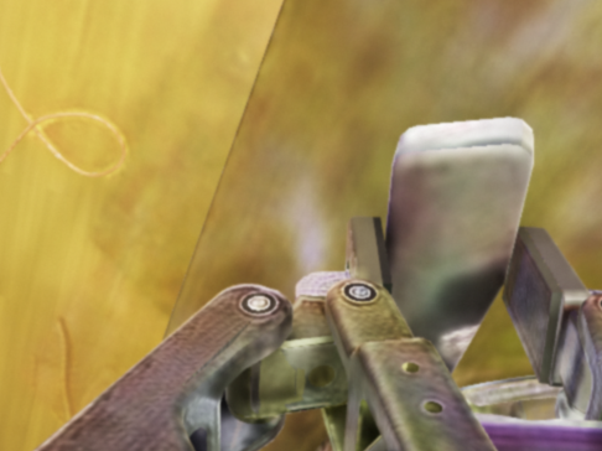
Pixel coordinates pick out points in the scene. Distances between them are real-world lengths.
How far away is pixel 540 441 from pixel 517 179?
66mm

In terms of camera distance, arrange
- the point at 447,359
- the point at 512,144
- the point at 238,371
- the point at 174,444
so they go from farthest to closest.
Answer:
the point at 447,359, the point at 512,144, the point at 238,371, the point at 174,444

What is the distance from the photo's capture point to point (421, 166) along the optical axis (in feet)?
0.492

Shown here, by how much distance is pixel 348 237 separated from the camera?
16.0 cm

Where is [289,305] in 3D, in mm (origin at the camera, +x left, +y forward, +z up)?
(2, 121, -14)

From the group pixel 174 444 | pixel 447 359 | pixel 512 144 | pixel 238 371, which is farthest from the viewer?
pixel 447 359

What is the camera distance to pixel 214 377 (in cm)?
10.3

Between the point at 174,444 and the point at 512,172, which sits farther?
the point at 512,172

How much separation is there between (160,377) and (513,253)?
0.099m

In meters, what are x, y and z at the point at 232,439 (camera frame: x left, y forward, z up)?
(0.012, 0.122, -0.038)

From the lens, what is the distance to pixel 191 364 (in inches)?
4.07

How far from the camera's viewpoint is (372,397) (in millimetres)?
95

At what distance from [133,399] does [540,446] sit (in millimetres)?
57

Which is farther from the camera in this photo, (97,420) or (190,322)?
(190,322)

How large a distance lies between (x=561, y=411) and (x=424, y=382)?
0.054m

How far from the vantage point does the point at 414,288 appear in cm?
17.1

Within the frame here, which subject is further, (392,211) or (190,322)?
(392,211)

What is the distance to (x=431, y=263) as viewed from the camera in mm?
165

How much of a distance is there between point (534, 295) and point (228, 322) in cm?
7.1

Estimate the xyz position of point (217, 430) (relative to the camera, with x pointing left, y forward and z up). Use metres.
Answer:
(0.013, 0.108, -0.032)

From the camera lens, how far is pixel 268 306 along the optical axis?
12.0 cm

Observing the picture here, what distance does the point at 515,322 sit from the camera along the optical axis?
16.1cm
